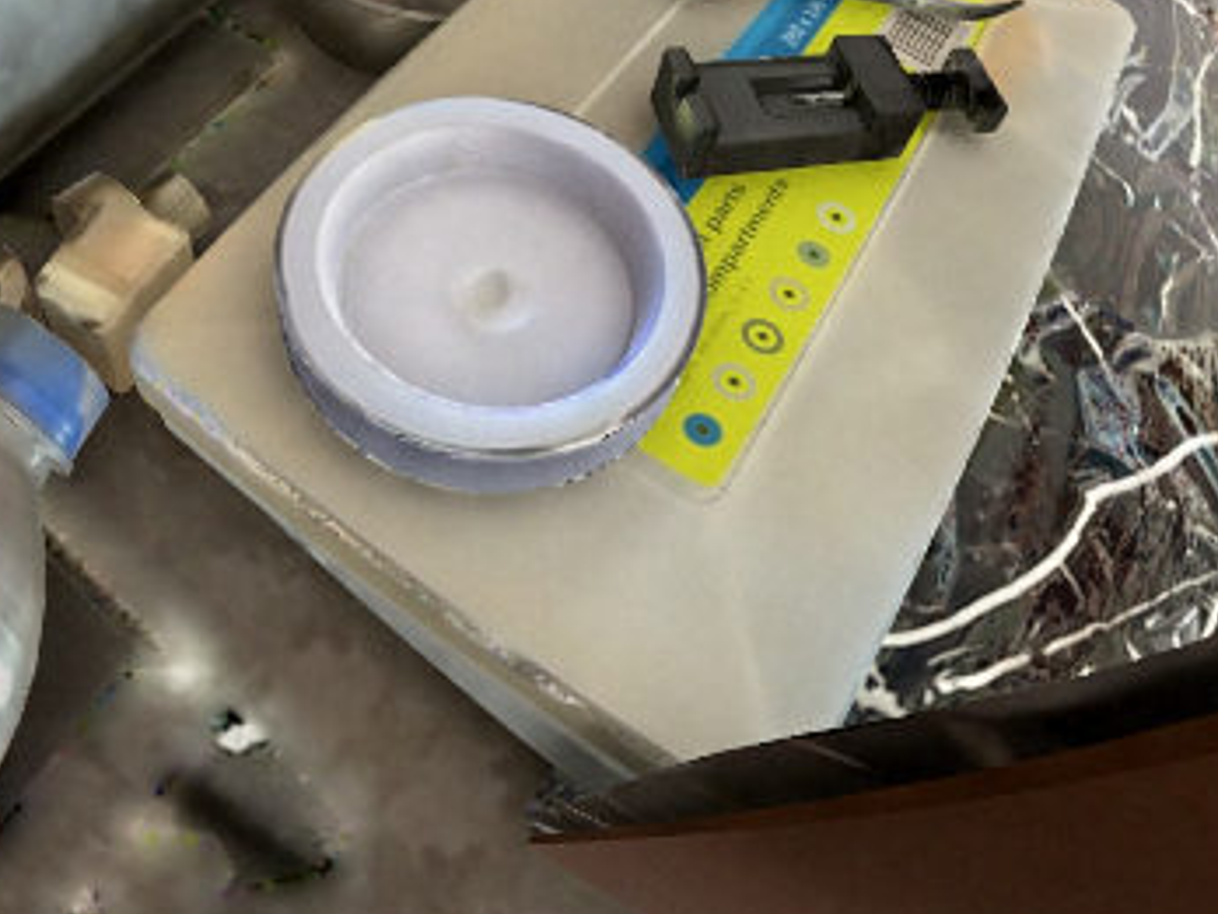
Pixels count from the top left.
1. Planning a pinch grasp on the white spool: how wide is it (centimetres)? A rough figure will do.
~8 centimetres
2. From this vantage point, how far off is the white spool (centimetres)? A rough figure will do.
~20 centimetres
